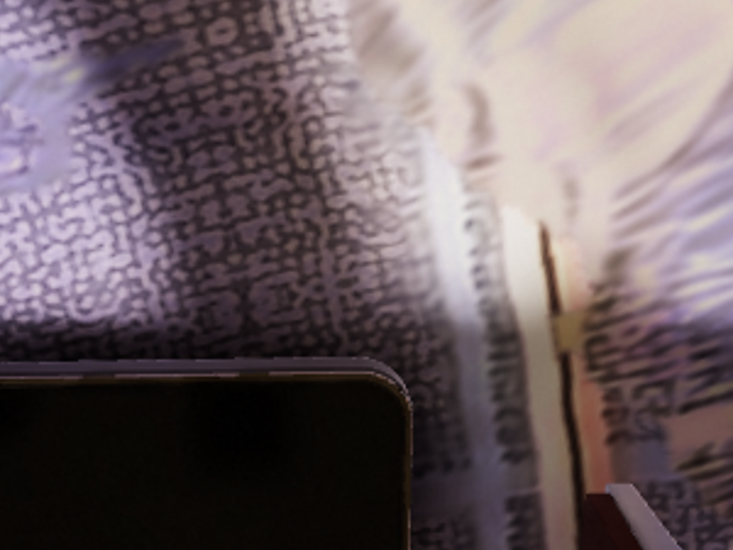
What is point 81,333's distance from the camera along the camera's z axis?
0.212 meters

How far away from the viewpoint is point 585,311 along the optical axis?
0.704 feet

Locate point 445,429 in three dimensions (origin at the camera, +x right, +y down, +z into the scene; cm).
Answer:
(1.4, 2.7, 22.0)

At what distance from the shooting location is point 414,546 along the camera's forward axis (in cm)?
22.7

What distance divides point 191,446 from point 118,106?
2.24 inches

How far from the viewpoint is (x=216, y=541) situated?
0.699 feet

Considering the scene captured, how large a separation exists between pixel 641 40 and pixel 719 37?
0.015 meters

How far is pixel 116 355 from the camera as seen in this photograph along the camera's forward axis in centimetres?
21.4

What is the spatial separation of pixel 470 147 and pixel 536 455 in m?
0.055

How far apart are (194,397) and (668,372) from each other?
8.0cm

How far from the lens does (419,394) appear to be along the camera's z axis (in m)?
0.218

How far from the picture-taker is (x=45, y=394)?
203 millimetres

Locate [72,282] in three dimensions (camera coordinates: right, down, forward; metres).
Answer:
(-0.049, 0.001, 0.209)

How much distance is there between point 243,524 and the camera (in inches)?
8.38

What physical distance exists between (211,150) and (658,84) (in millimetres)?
74

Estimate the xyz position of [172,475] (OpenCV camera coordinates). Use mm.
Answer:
(-32, 33, 209)

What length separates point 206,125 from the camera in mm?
202

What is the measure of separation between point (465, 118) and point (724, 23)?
48 mm
